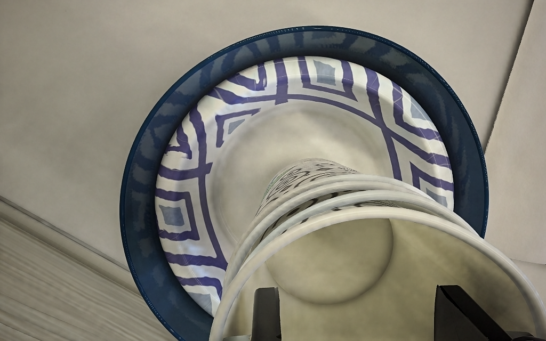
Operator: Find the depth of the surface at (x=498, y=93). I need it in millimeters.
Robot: about 302 mm
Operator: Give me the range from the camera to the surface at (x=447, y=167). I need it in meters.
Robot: about 0.25 m
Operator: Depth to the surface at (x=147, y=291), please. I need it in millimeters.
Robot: about 240 mm
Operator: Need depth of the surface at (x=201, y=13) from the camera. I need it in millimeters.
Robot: about 278 mm
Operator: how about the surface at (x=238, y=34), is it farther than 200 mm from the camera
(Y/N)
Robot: Y
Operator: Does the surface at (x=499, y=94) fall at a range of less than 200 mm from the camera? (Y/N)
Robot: N
